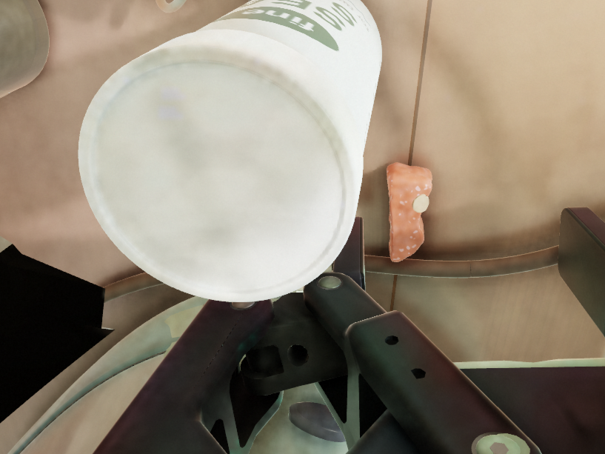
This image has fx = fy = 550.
Input: What is the distance between the camera and the white canister at 259,133?
Output: Its depth is about 0.078 meters.
Input: What's the distance from my viewpoint to pixel 182,393?
Output: Roughly 0.092 meters.
Input: Ranking pixel 386,29 and pixel 210,239 by distance from the camera, which comes out farther?
Output: Pixel 386,29 is farther.
